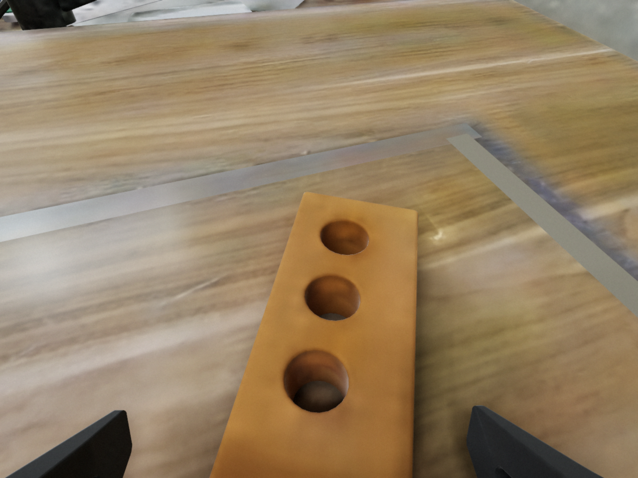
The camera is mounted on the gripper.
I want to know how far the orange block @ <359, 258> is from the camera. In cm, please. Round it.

Looks like 13 cm.

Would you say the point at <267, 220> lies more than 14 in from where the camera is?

No

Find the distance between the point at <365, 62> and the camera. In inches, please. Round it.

It's 12 in away.

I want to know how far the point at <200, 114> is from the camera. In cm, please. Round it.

I'd estimate 25 cm.

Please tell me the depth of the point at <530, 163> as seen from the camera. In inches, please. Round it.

That's 9 in.

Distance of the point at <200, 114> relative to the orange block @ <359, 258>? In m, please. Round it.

It's about 0.18 m.

